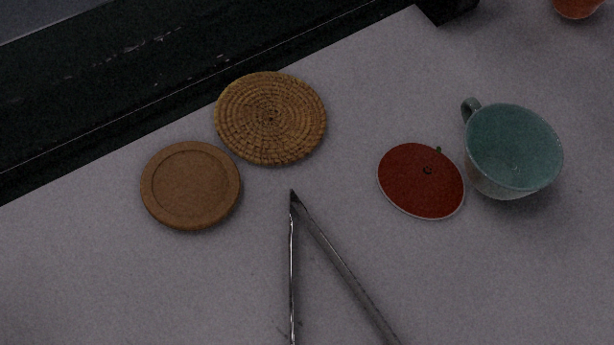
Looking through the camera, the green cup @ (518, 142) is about 689 mm away.
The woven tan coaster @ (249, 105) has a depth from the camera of 704 mm.
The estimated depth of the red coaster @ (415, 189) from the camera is 681 mm.
